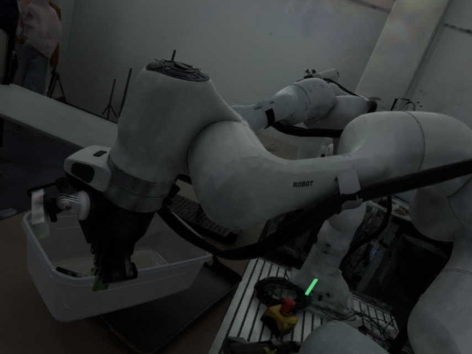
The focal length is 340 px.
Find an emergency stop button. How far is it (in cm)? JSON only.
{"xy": [280, 315], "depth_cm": 102.1}
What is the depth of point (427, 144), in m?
0.451
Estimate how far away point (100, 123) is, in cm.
201.0
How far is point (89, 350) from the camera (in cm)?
60.3
